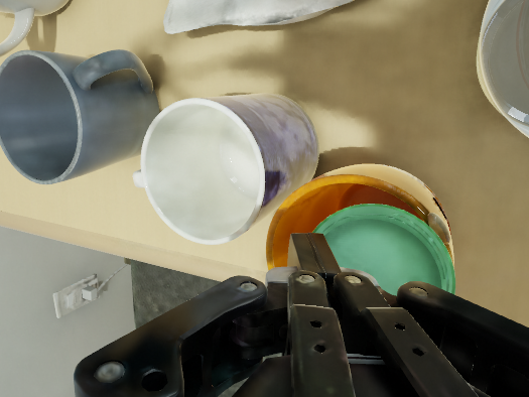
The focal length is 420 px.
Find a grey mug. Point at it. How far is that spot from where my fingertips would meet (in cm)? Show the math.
Where the fingertips would meet: at (304, 256), depth ~ 17.6 cm
Grey mug: at (57, 117), depth ~ 34.2 cm
Ahead = object depth - fingertip depth = 34.2 - 17.6 = 16.6 cm
Right of the fingertips ~ -17.5 cm
Down from the fingertips ~ -8.6 cm
Total distance = sqrt(ahead**2 + right**2 + down**2) = sqrt(16.6**2 + (-17.5)**2 + (-8.6)**2) = 25.6 cm
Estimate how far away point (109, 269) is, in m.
1.044
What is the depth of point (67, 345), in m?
0.953
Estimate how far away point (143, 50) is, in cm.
33.6
